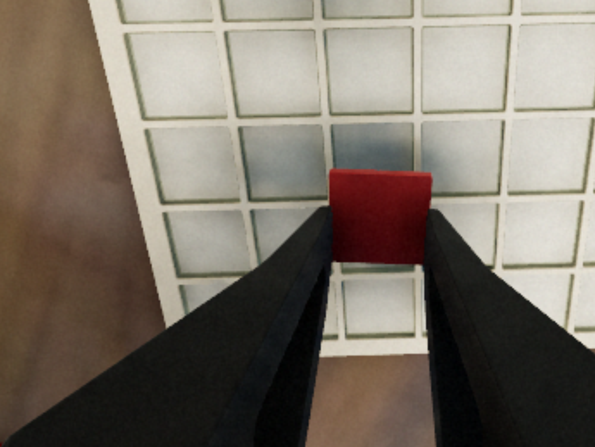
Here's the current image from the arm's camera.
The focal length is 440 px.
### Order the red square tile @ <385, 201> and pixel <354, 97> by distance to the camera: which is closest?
red square tile @ <385, 201>

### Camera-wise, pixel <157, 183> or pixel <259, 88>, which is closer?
pixel <259, 88>

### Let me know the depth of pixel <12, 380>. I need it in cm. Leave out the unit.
23.0

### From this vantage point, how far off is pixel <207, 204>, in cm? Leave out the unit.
16.1

